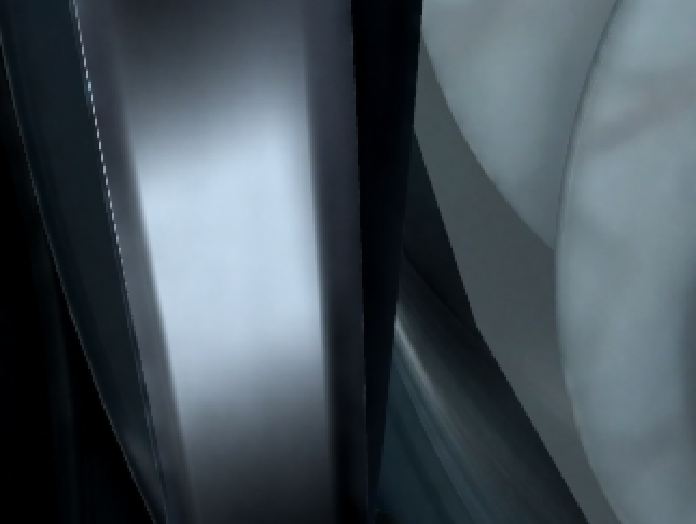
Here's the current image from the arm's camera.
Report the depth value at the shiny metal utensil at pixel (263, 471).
8.3 cm

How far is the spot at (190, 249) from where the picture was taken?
7.8 cm

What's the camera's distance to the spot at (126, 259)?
7.8 cm

